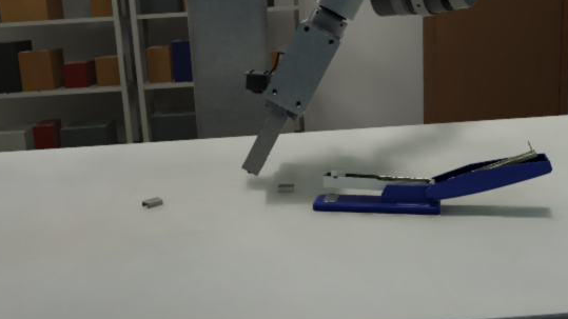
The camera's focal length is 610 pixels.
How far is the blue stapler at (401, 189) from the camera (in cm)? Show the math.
True size ~ 22.0 cm
Opposite edges: (313, 203), (551, 167)
Size in pixels = sqrt((551 - 313)**2 + (203 - 167)**2) = 241 px
Distance = focal length * true size / size in pixels = 610 * 22.0 / 241 = 55.7 cm
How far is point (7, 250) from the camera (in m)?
0.549
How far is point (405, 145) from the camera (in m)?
0.854
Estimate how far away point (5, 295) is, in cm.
45.7
